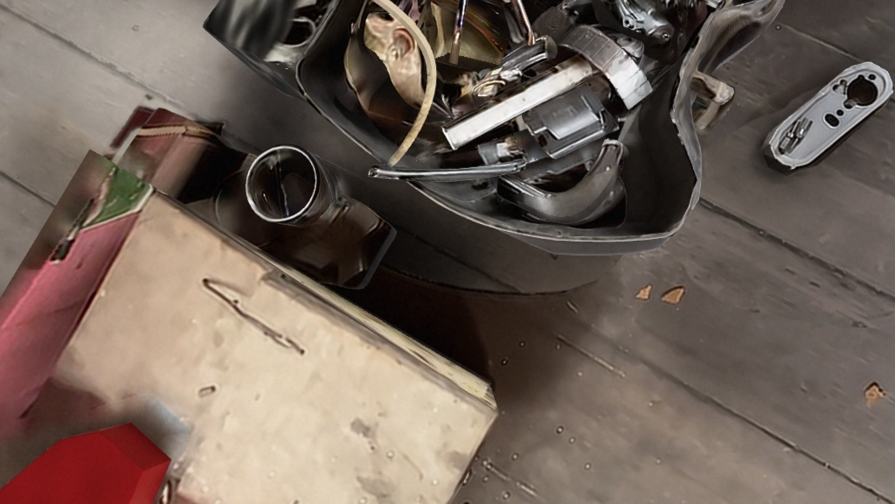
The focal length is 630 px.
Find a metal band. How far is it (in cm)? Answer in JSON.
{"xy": [580, 41], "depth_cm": 57.2}
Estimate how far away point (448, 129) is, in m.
0.569
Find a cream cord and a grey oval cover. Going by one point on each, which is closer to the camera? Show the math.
Cream cord: pixel (419, 33), depth ~ 41.3 cm
Grey oval cover: pixel (849, 101), depth ~ 60.4 cm
Compare the depths: 41.3 < 60.4
Closer to the camera: cream cord
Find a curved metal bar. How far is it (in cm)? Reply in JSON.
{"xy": [608, 160], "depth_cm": 56.6}
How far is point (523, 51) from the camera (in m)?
0.610
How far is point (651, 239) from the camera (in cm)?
50.2
